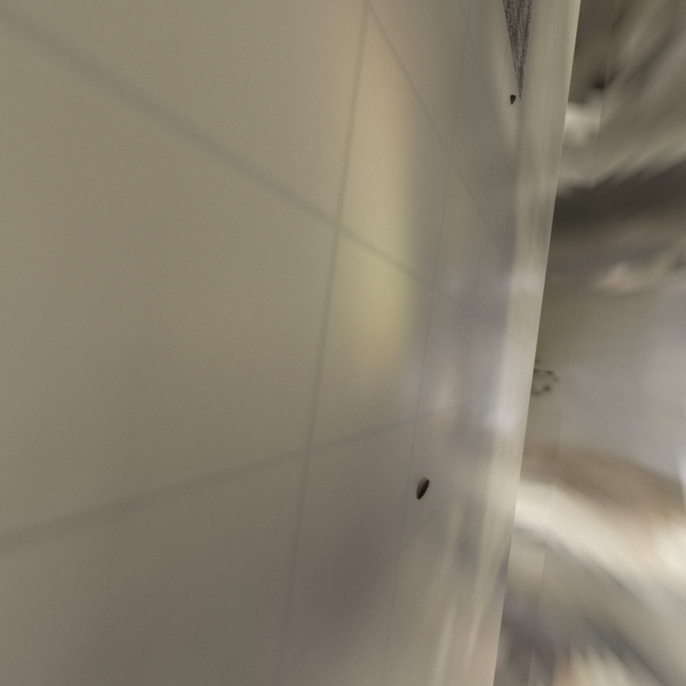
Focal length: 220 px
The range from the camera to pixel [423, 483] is 28.0 cm.
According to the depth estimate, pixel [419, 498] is 28.3 cm from the camera.
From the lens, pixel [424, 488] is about 28.5 cm away.
